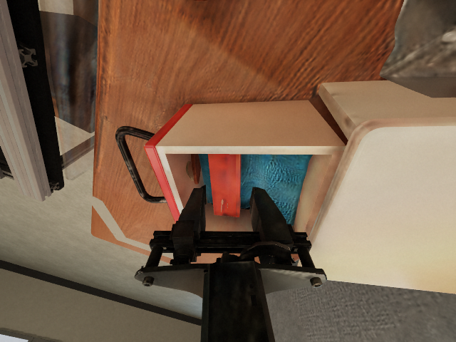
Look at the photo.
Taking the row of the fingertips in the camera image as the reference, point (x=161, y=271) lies below it.
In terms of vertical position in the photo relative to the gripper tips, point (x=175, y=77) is further up.
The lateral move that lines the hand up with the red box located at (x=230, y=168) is 0.2 cm to the right.
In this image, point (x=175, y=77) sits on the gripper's left.
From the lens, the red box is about 14.8 cm away.
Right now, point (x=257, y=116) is 6.8 cm from the gripper tips.
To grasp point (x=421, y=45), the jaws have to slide right.
